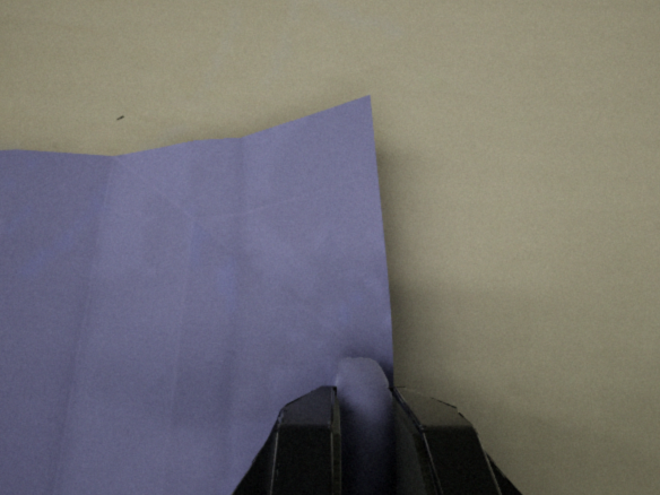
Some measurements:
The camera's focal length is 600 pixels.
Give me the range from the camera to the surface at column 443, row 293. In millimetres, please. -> It's roughly 148 mm from the lens.
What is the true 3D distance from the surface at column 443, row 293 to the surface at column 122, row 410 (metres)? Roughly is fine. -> About 0.08 m.
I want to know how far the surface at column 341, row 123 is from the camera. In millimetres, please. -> Its depth is about 142 mm.
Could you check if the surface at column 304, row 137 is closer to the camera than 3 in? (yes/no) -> no
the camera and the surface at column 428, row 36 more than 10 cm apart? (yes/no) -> yes
